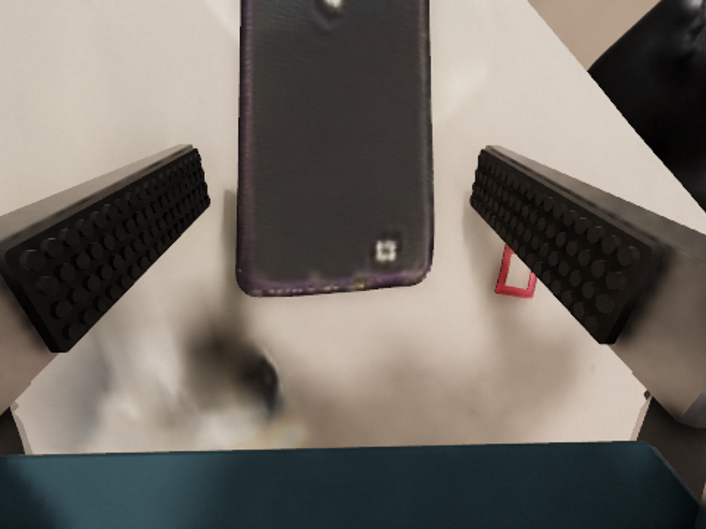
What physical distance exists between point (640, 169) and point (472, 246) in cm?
8.3

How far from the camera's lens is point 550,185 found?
2.97 inches

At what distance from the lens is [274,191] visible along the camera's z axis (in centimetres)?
14.0

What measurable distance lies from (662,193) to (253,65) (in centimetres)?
18.8

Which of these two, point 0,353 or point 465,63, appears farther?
point 465,63

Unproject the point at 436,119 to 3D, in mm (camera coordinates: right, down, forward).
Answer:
(36, -64, 144)

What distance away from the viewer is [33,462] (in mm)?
21

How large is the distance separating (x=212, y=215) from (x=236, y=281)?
0.098ft

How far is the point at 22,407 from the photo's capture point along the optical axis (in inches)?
5.34

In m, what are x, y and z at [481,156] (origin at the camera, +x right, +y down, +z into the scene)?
(0.043, -0.036, 0.109)

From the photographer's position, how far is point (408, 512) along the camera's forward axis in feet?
0.06

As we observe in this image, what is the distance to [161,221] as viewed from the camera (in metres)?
0.09

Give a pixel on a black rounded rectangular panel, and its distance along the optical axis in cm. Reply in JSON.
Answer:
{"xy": [364, 229], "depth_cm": 14.0}

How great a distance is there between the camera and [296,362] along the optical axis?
13.9 cm

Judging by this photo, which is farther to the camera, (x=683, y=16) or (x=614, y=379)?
(x=683, y=16)

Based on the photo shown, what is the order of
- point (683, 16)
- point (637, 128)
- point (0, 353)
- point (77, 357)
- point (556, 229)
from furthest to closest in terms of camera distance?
point (637, 128)
point (683, 16)
point (77, 357)
point (556, 229)
point (0, 353)

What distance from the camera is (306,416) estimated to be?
0.452 ft

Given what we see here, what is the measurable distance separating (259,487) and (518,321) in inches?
5.66
